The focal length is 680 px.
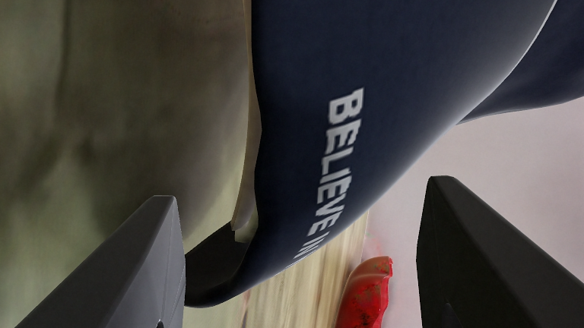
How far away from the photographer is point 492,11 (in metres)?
0.107

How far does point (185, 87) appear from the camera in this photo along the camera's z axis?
17.0 cm

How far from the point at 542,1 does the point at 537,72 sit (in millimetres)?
35

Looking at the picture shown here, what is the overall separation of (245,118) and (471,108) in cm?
10.3

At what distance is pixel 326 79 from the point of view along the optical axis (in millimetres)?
84

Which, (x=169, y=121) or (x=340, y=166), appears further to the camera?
(x=169, y=121)

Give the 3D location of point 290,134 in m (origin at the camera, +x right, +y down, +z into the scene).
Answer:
(0.000, -0.004, 0.085)

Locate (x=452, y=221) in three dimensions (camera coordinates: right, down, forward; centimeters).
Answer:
(1.6, 0.6, 6.8)

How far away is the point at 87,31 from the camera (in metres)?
0.121

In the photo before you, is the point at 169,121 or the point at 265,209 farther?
the point at 169,121

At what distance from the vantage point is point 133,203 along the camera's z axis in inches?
6.03

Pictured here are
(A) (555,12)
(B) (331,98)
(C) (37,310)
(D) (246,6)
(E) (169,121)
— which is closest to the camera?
(C) (37,310)

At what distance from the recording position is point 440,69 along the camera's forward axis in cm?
10.1

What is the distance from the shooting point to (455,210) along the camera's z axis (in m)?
0.068

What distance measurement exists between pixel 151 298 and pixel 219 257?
0.089 metres

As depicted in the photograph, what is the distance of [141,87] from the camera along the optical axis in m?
0.147

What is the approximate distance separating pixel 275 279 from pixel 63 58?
221 millimetres

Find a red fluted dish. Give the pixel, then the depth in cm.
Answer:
(371, 282), 60.9 cm
